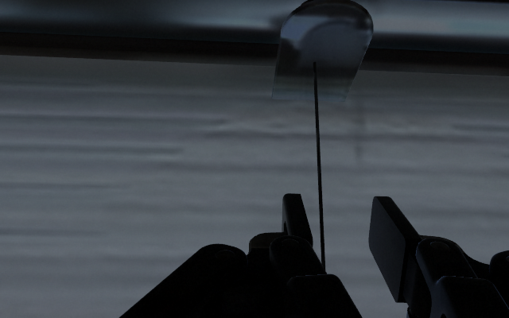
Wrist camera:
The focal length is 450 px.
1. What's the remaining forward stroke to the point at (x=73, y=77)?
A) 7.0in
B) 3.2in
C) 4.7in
B) 3.2in
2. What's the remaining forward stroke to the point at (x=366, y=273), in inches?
0.6in.
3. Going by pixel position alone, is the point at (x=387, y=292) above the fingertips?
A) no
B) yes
A) no
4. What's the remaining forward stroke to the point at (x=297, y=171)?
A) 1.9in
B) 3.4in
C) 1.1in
A) 1.9in
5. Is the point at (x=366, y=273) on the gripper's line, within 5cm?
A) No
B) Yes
B) Yes
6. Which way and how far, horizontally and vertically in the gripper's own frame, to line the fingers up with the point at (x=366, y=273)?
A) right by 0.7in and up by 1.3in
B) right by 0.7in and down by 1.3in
B) right by 0.7in and down by 1.3in
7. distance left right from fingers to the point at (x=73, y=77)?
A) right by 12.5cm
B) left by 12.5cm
B) left by 12.5cm
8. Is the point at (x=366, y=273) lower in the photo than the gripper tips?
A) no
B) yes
B) yes
